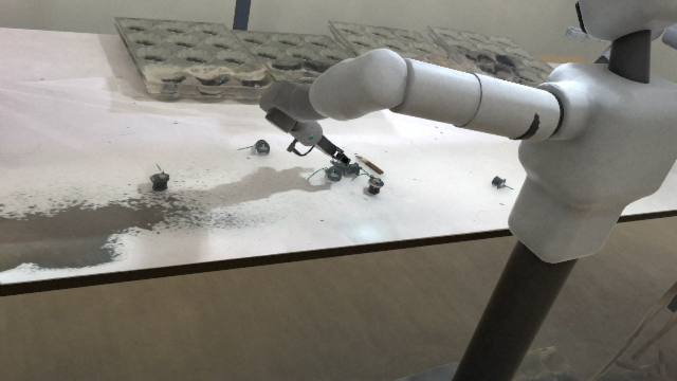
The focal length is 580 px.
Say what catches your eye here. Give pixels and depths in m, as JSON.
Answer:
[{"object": "stacked plastic trays", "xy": [188, 59], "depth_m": 1.755}, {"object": "dark flanged cylinder", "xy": [158, 181], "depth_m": 1.196}]

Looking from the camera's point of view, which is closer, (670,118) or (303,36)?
(670,118)

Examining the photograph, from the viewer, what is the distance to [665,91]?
1032 mm

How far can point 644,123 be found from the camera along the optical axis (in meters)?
0.982

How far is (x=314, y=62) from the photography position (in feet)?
6.258

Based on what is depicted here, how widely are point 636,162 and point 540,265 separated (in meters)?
0.296

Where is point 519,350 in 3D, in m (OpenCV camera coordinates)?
(0.418, 0.369, 1.347)

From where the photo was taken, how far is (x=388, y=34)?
243.8cm

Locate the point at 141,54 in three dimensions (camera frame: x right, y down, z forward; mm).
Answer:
(-569, -392, 1685)

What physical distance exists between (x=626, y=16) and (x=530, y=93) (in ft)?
0.742

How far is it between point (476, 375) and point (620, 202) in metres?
0.553

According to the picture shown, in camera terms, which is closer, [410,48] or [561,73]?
[561,73]

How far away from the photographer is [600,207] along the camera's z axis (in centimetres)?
110.9

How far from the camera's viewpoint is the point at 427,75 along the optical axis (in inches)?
33.92

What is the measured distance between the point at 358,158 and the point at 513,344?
0.590m

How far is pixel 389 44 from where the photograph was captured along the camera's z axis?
7.687 ft

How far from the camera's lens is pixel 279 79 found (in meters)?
1.757

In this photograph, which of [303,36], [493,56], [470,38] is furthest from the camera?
[470,38]
